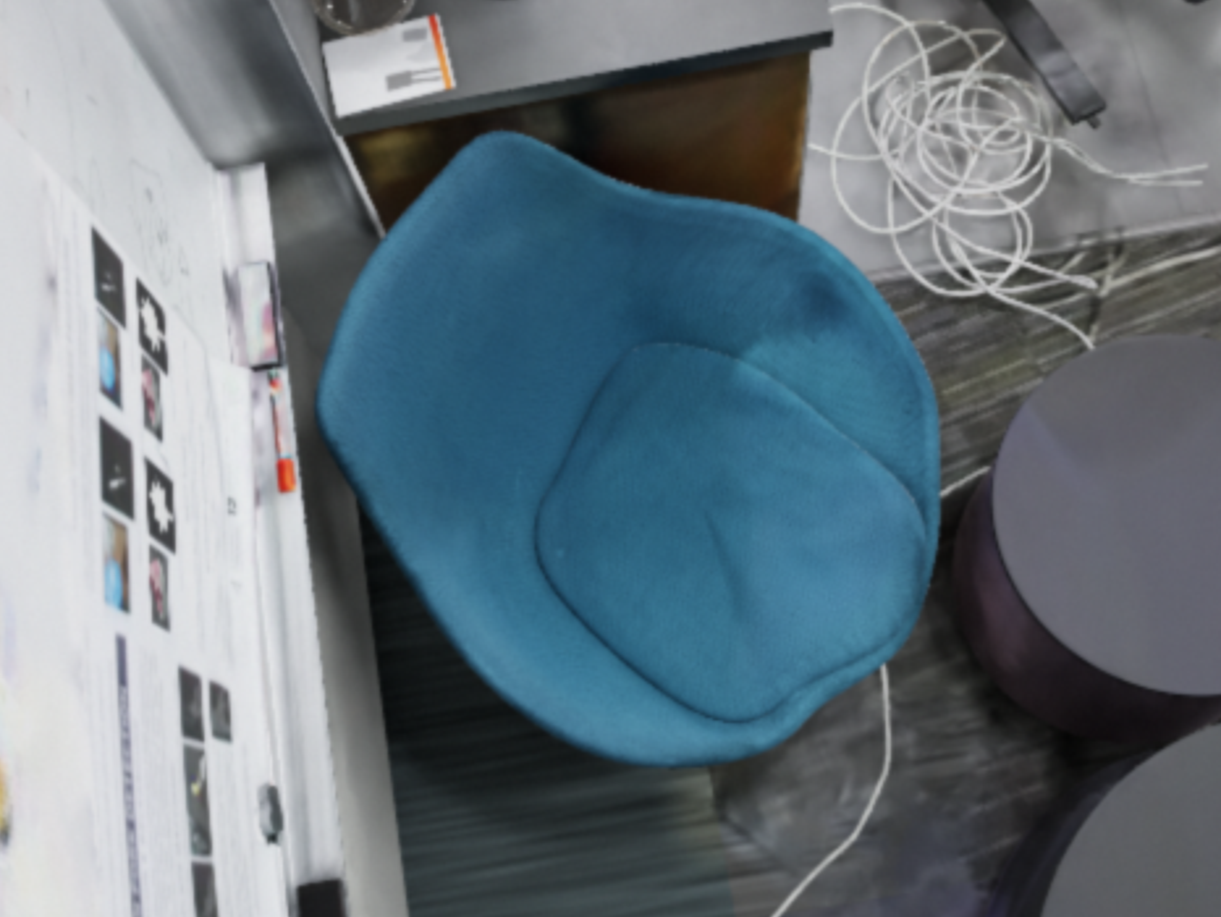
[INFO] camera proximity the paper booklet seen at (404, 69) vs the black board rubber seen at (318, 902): the black board rubber
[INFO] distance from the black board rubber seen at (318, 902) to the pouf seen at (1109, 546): 3.7ft
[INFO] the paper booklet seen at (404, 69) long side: 0.5ft
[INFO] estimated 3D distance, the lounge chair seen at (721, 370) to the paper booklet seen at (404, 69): 2.1ft
